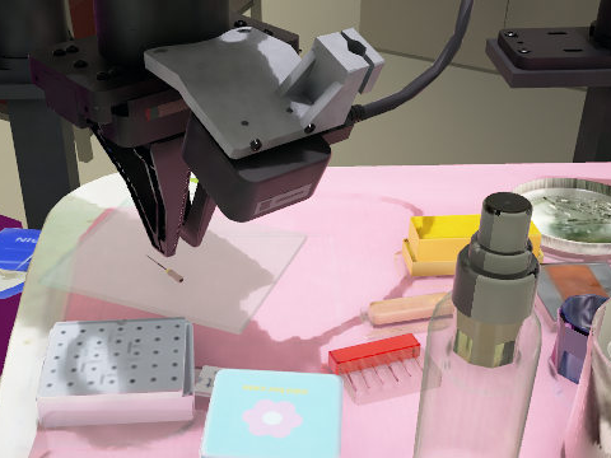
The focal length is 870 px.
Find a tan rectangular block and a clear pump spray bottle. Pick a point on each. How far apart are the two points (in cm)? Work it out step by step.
Tan rectangular block: at (419, 302), depth ≈ 40.9 cm
Clear pump spray bottle: at (465, 384), depth ≈ 27.3 cm
Difference in the image plane ≈ 2.2 cm
Depth difference = 40.9 - 27.3 = 13.6 cm
Total distance = √(difference in the image plane² + depth difference²) = √(2.2² + 13.6²) = 13.8 cm
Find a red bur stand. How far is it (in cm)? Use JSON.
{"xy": [382, 358], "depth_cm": 37.7}
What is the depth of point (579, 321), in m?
0.38
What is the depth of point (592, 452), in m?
0.31
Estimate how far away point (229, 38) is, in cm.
35.0
